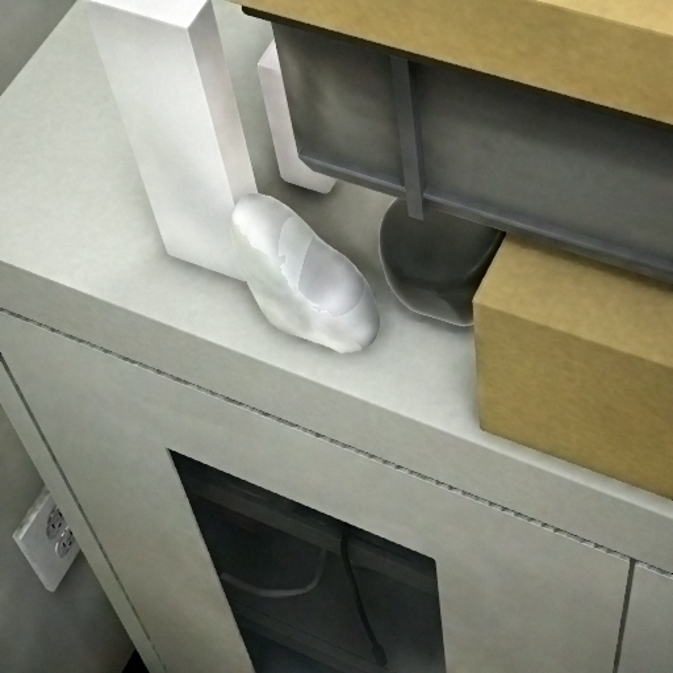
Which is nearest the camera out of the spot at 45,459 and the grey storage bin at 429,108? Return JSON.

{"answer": "grey storage bin at 429,108"}

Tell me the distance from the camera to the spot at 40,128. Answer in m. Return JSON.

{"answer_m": 0.887}

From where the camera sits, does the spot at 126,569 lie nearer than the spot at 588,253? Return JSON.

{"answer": false}

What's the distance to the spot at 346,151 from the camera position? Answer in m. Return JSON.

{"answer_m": 0.664}

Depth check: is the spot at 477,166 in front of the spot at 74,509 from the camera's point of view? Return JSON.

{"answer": true}

